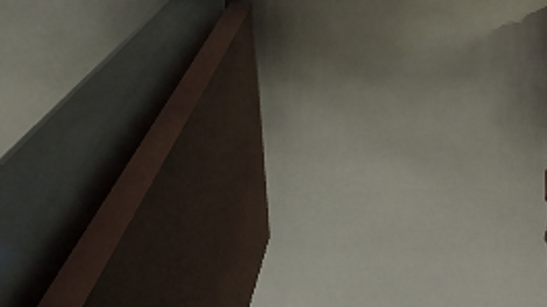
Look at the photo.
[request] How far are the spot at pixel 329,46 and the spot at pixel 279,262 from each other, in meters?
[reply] 0.056 meters or so.
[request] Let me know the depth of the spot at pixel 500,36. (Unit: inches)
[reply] Looks like 3.3 inches.
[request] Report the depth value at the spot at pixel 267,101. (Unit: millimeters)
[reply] The spot at pixel 267,101 sits about 99 millimeters away.
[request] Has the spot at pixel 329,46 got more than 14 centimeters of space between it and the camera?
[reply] no
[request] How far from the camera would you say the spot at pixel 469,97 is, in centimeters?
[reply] Looks like 9.4 centimeters.
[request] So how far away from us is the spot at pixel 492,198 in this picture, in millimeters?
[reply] Depth: 113 millimeters.
